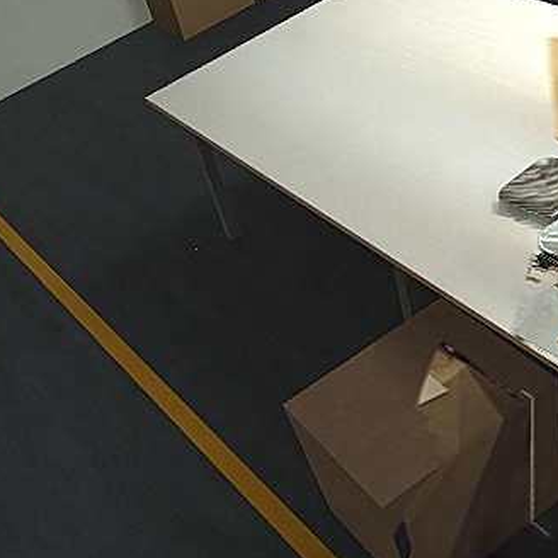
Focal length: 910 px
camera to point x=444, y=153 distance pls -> 9.7 feet
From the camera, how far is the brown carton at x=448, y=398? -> 7.9 feet
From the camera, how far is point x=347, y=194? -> 9.5 feet
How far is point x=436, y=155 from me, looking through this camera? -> 9.7 feet
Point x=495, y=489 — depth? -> 8.1 feet
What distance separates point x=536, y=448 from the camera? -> 8.1 feet
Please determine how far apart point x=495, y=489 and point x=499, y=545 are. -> 0.9 feet
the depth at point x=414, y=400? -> 7.9 feet
